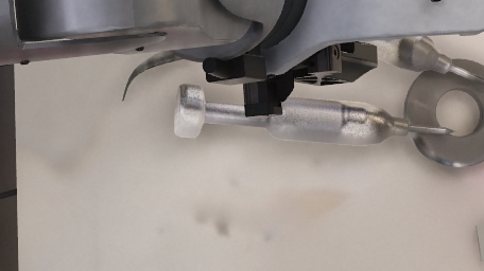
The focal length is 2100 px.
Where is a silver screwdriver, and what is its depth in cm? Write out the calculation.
Pixel: (363, 122)
Edge pixels: (314, 142), (316, 98)
Size in the image = sqrt((316 - 314)^2 + (142 - 98)^2) = 44 px
Actual size ≈ 2.0 cm
Distance from the camera = focal length * actual size / size in the image = 2100 * 2.0 / 44 = 95.5 cm
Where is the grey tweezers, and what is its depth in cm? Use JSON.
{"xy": [167, 57], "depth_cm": 93.5}
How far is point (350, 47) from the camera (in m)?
0.838
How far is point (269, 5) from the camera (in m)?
0.733
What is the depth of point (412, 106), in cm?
95.0
